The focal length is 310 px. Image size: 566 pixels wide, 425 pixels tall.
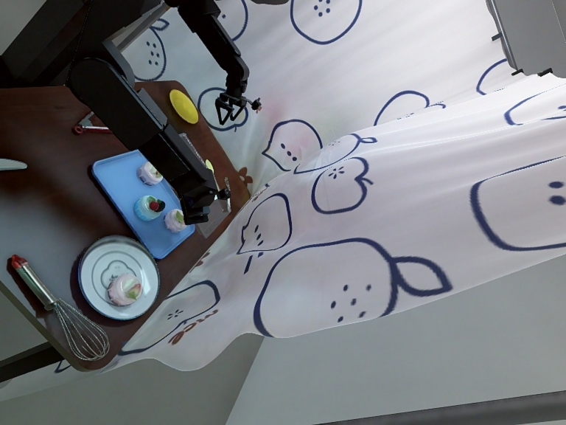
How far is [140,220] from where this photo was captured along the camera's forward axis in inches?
34.25

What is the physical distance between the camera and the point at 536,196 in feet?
1.37

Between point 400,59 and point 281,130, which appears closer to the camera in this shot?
point 400,59

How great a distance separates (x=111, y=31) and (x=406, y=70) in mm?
976

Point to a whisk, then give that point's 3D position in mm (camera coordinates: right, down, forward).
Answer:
(50, 298), at (-436, 161, 590)

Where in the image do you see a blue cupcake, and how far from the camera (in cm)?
(145, 210), 85.7 cm

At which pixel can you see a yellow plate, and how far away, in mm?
(189, 112), 1304 mm

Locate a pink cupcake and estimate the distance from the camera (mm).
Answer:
[177, 225], 936 mm

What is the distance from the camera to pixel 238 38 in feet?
4.04

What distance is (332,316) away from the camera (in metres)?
0.43

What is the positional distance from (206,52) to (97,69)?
33.28 inches

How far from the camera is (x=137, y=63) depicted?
1.39 metres

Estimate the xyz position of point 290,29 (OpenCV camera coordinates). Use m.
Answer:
(0.026, -0.675, 1.160)

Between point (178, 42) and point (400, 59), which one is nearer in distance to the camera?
point (400, 59)

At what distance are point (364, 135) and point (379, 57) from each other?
407 mm

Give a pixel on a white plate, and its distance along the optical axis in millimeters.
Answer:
(102, 268), 720 millimeters

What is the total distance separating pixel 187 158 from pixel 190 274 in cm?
41.2

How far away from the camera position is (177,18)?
1264 mm

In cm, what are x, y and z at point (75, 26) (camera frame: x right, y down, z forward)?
(-53.1, -47.6, 80.5)

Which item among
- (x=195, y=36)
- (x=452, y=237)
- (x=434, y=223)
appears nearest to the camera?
(x=452, y=237)

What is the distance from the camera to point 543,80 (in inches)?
33.68

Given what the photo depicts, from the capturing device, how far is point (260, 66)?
1.24 m
